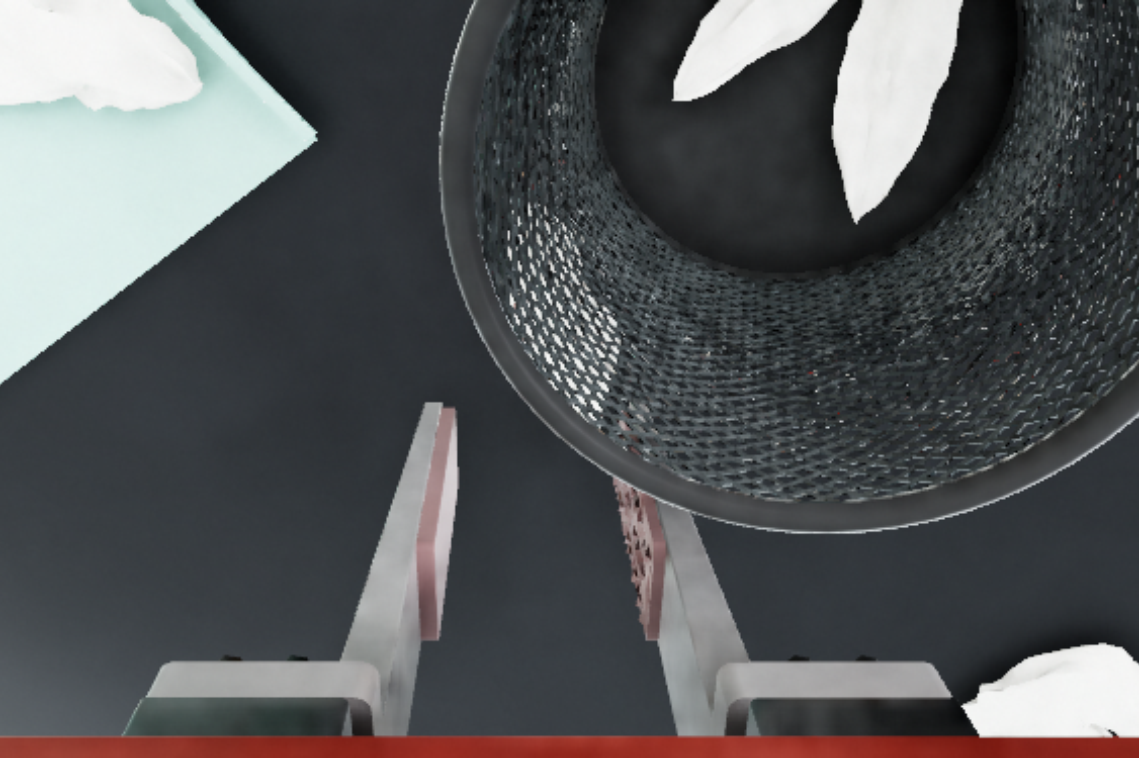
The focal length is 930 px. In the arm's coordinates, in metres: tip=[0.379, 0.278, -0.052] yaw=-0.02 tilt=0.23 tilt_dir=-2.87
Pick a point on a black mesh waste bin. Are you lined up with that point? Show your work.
Black mesh waste bin: pixel (737, 201)
Where the gripper would land: (556, 394)
Offset right in the image ≈ 0.037 m
Offset up in the image ≈ 0.049 m
Image right, in the arm's axes = (cos(yaw), sin(yaw)) = (cos(-0.02), sin(-0.02)) = (1.000, -0.020)
Image up, in the arm's axes = (-sin(yaw), cos(yaw)) = (0.020, 1.000)
Move = offset right · image right + offset up · image up = 0.037 · (1.000, -0.020) + 0.049 · (0.020, 1.000) = (0.038, 0.048) m
Goal = tip + move = (0.379, 0.278) + (0.038, 0.048) = (0.417, 0.326) m
Distance to move = √(0.038² + 0.048²) = 0.061 m
Lined up (within 0.02 m)? 0.061 ≥ 0.02, so no
